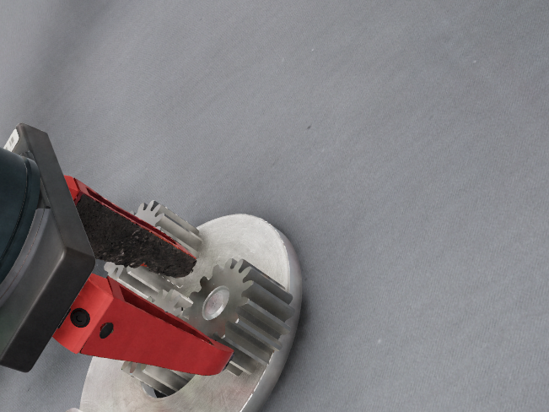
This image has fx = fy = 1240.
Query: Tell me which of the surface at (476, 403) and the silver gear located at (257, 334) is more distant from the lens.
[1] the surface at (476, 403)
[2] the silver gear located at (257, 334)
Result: [2] the silver gear located at (257, 334)
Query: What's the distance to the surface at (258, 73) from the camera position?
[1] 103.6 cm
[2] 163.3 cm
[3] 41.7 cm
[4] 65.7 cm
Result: [4] 65.7 cm
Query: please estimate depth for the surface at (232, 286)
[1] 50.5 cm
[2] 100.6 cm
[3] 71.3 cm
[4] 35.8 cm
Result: [1] 50.5 cm
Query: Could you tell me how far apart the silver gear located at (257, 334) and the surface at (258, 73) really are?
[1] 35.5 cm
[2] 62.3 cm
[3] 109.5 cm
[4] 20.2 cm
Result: [4] 20.2 cm
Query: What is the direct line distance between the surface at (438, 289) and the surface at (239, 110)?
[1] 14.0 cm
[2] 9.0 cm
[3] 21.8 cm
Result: [3] 21.8 cm
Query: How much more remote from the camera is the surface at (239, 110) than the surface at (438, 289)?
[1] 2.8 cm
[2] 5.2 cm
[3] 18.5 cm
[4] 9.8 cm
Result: [3] 18.5 cm
